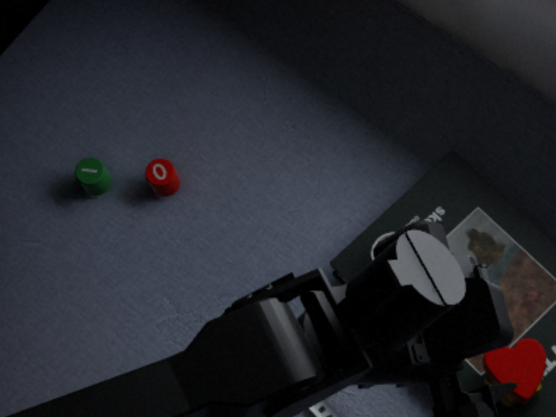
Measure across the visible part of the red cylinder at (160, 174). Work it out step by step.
Actual size: about 3.8 cm
Edge pixels: (153, 160), (171, 195)
Apparent size = sqrt((171 - 153)^2 + (195 - 160)^2) = 39 px
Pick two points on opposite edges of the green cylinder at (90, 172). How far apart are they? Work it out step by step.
Actual size: about 3.8 cm
Edge pixels: (80, 162), (108, 190)
Apparent size = sqrt((108 - 80)^2 + (190 - 162)^2) = 40 px
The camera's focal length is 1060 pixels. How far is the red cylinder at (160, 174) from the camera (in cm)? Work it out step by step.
Depth = focal length * actual size / apparent size = 1060 * 3.8 / 39 = 103.3 cm
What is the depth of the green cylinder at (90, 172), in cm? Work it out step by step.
Depth = focal length * actual size / apparent size = 1060 * 3.8 / 40 = 100.7 cm
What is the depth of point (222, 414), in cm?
65.6
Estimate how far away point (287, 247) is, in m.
1.015
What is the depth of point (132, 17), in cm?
109.1
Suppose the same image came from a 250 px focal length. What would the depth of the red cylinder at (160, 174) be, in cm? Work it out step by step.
Depth = focal length * actual size / apparent size = 250 * 3.8 / 39 = 24.4 cm
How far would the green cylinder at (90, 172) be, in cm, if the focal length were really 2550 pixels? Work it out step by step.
Depth = focal length * actual size / apparent size = 2550 * 3.8 / 40 = 242.2 cm
